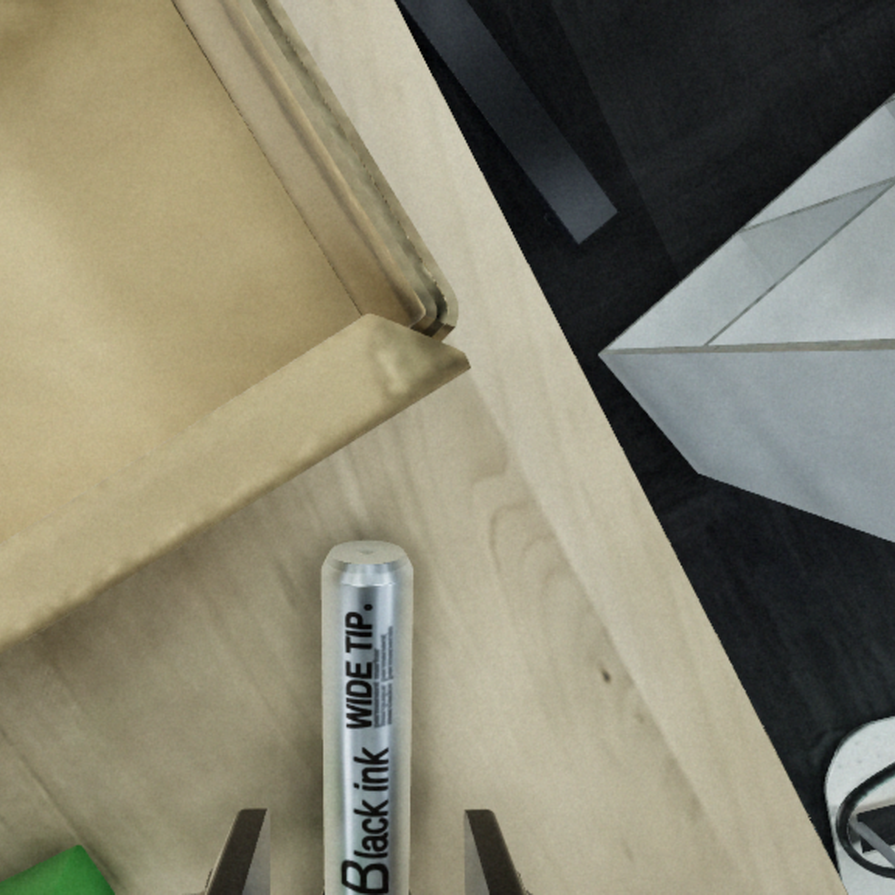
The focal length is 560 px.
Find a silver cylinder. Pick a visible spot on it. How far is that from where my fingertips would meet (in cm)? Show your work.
Where the fingertips would meet: at (365, 847), depth ~ 13.0 cm
Silver cylinder: at (359, 658), depth ~ 12.0 cm
Forward = object depth - fingertip depth = 12.0 - 13.0 = -1.0 cm
Right of the fingertips ~ -0.1 cm
Down from the fingertips ~ -4.8 cm
Distance = sqrt(forward**2 + right**2 + down**2) = sqrt((-1.0)**2 + (-0.1)**2 + (-4.8)**2) = 4.9 cm
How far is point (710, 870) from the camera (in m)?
0.153
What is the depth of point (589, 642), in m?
0.142
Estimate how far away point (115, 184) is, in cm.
12.1
